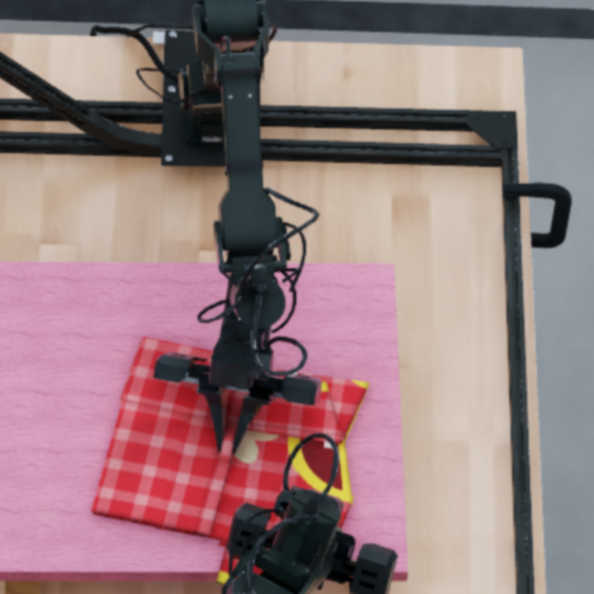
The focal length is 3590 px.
Camera-to-board at pixel x=36, y=352 range? Reply in plain English. -> The camera is 418cm from the board at pixel x=36, y=352.
Give me the range from the camera to point x=167, y=103. Reply in plain English. -> I'd estimate 449cm.
From the camera, how far is point x=245, y=550? Reply in plain English. -> Roughly 397cm.
I want to know how far point x=233, y=409 is from the camera. Reply in plain English. -> Around 412cm.
Please compute the straight-line distance between point x=260, y=554 and the board at pixel x=36, y=352. Reply in plain English. -> About 48cm, straight-line.
What is the depth value of point x=260, y=554? Reply in plain English. -> Somewhere near 384cm.
So is point x=367, y=483 further from the camera than 200cm, would you say? Answer yes or no. -> Yes.
Estimate how far from the lens point x=344, y=514 is. Reply in plain English. -> Its depth is about 406cm.
